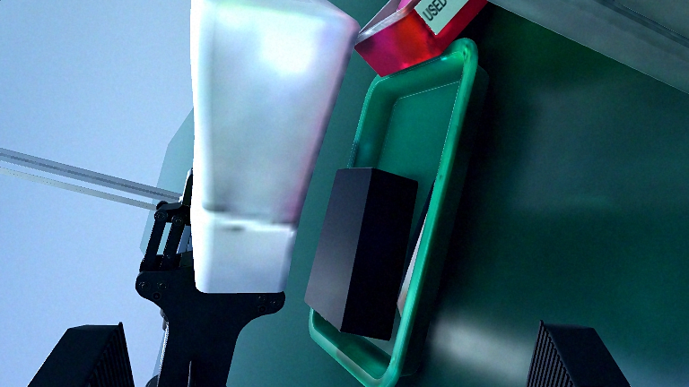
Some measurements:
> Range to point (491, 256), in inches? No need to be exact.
Approx. 15 inches
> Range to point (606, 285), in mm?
Approx. 290 millimeters
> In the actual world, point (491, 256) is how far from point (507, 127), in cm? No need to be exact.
Approx. 9 centimeters
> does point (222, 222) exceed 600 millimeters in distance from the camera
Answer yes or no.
No
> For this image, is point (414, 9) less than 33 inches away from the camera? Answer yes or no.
Yes
